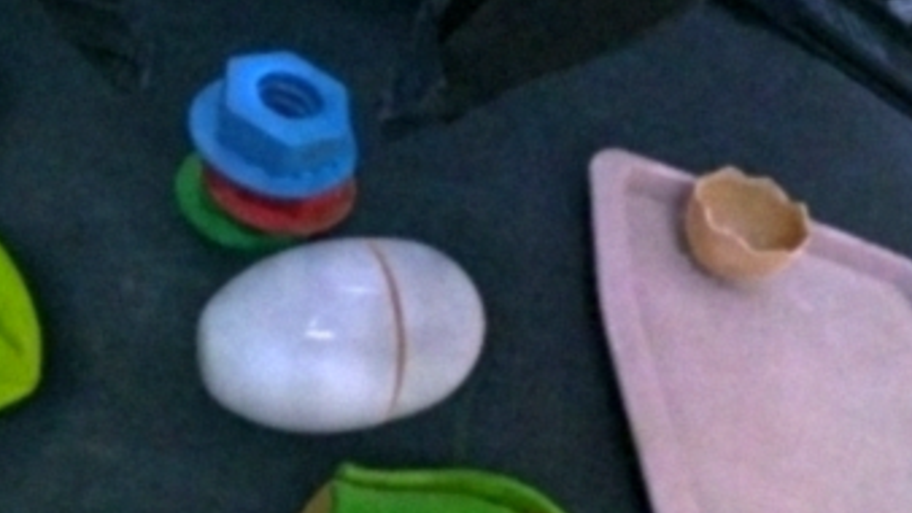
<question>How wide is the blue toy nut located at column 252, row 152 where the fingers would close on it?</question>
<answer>31mm</answer>
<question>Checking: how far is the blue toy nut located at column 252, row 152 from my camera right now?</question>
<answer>122mm</answer>
